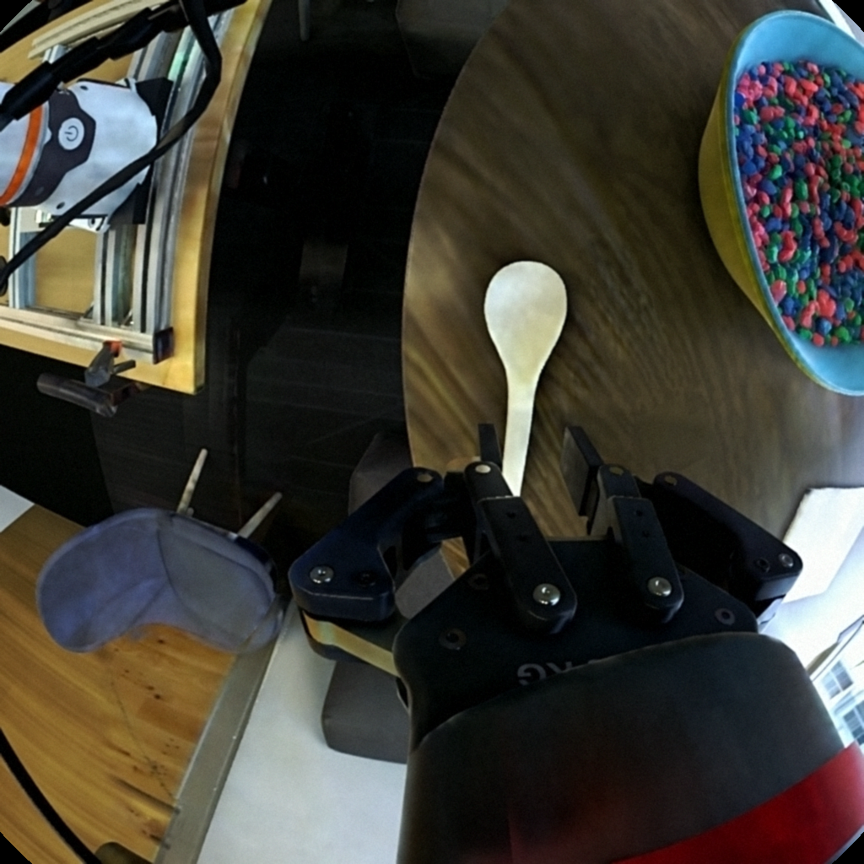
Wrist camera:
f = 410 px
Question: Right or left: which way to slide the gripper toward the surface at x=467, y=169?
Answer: left

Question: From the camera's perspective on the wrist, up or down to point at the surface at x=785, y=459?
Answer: down

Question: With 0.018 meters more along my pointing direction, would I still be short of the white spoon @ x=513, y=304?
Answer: yes

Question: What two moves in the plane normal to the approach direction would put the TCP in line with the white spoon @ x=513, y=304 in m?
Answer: left: 0.005 meters, up: 0.055 meters

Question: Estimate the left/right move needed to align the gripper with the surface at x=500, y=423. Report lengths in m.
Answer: left: 0.008 meters

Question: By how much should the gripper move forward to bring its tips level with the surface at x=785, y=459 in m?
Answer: approximately 0.034 meters

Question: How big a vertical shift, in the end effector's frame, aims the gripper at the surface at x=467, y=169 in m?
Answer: up: 0.118 meters

